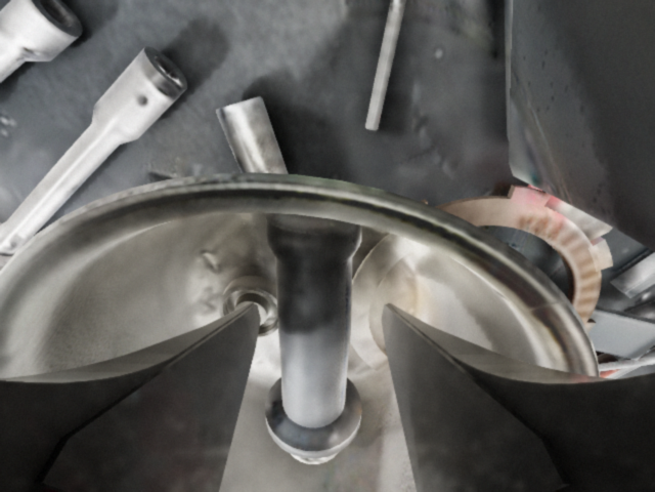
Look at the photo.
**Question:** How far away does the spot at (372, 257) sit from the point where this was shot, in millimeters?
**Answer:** Looks like 136 mm.

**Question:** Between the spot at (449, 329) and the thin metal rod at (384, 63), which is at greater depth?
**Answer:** Farther: the spot at (449, 329)

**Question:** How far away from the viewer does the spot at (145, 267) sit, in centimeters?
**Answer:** Its depth is about 11.9 cm.

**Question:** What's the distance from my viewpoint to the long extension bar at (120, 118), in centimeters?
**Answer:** It's 11.8 cm away.

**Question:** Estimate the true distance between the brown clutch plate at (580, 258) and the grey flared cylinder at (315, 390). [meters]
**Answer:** That's roughly 0.128 m.

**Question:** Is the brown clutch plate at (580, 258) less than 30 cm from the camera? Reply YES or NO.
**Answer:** YES

